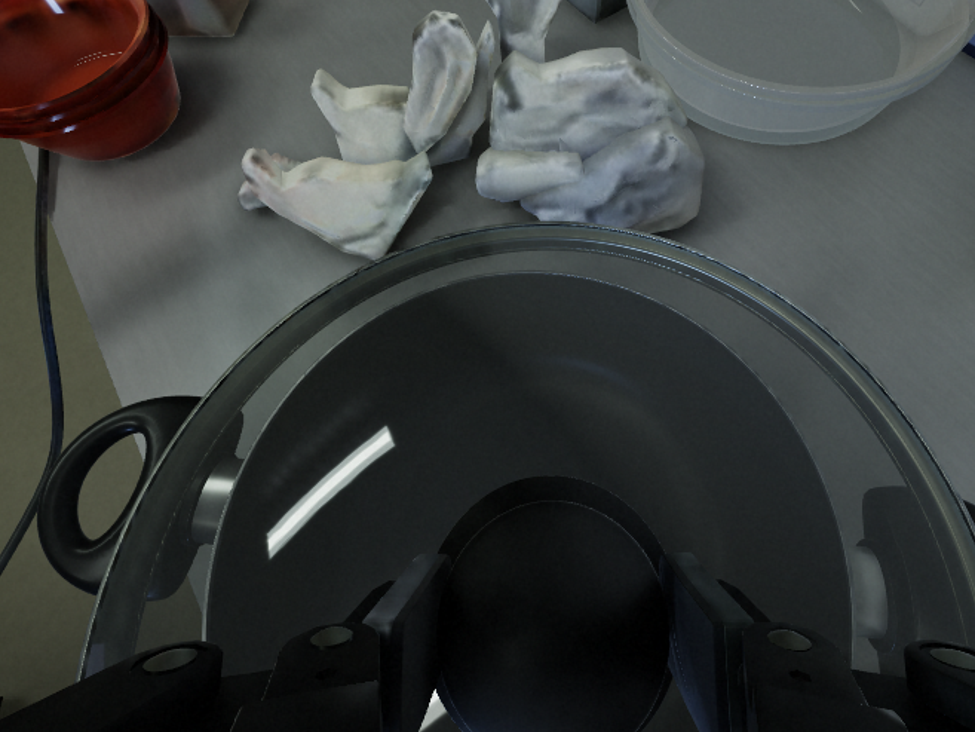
The crumpled white cloth at 621,150: how far in front of the fingers, along the direction the hand points in centimetres?
=> ~19.5 centimeters
Lateral shift needed to align the end effector with the crumpled white cloth at 621,150 in centimetres?
=> 5.1 centimeters to the right
